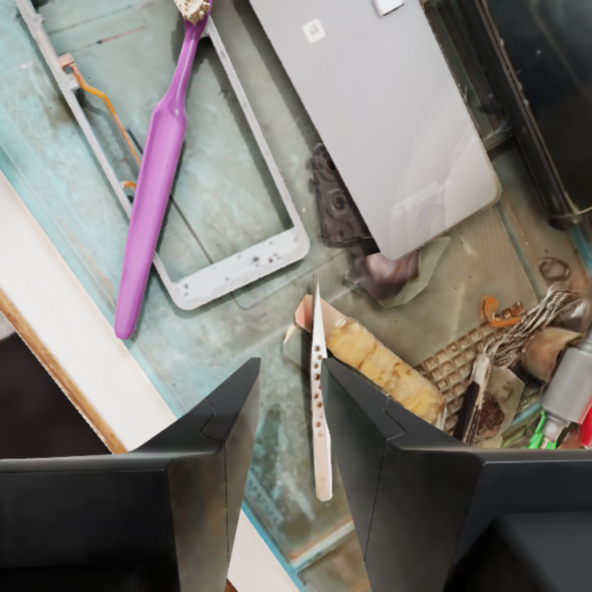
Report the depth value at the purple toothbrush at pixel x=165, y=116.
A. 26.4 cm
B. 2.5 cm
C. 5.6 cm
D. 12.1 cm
D.
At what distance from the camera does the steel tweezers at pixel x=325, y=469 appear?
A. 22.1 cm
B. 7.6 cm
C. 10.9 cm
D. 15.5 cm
D.
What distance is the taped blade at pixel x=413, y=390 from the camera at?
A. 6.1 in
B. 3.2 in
A.
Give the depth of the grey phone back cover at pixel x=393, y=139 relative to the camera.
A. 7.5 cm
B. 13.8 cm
B.
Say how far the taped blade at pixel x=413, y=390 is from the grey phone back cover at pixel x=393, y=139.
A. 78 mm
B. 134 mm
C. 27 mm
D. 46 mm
B.
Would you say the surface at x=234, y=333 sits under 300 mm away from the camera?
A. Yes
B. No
A.
